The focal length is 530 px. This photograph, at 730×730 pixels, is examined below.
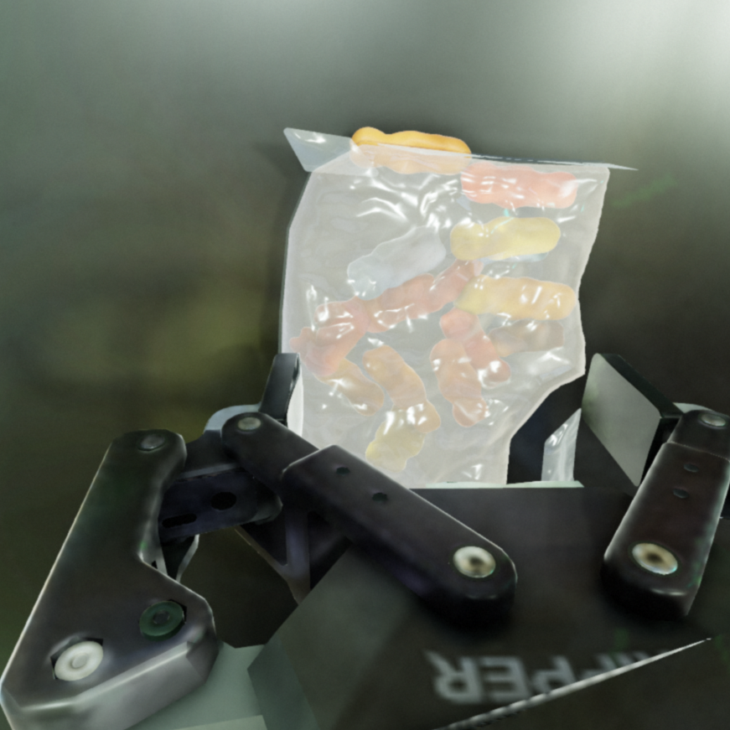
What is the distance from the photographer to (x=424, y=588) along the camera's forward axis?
0.235 ft

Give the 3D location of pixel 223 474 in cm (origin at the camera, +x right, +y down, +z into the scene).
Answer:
(-2.9, 2.2, 10.7)

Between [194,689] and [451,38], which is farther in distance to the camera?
[451,38]

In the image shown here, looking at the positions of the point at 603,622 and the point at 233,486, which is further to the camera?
the point at 233,486

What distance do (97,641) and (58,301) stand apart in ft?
0.424

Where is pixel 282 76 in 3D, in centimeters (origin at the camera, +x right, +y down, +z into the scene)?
(-2.2, -7.6, 14.4)

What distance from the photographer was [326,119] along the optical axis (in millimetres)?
149

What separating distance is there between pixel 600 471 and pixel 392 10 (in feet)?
0.560

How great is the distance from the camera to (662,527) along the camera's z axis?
79 millimetres

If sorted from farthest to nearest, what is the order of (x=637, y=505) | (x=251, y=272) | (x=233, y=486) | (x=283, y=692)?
(x=251, y=272) > (x=233, y=486) > (x=637, y=505) > (x=283, y=692)

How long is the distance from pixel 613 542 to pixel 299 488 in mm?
50

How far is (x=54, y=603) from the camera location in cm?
7.0

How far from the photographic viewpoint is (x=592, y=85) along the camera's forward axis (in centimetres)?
15.0

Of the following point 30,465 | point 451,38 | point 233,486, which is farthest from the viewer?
point 30,465

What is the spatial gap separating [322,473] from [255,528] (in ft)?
0.117

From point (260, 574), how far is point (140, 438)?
13.3cm

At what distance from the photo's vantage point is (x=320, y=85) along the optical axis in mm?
146

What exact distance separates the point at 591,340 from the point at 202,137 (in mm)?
138

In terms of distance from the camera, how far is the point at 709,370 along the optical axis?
0.623ft

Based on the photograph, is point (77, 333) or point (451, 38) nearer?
point (451, 38)

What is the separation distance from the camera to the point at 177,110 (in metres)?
0.146

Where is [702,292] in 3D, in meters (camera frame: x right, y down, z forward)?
(0.112, -0.024, 0.177)

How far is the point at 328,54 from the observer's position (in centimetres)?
14.3
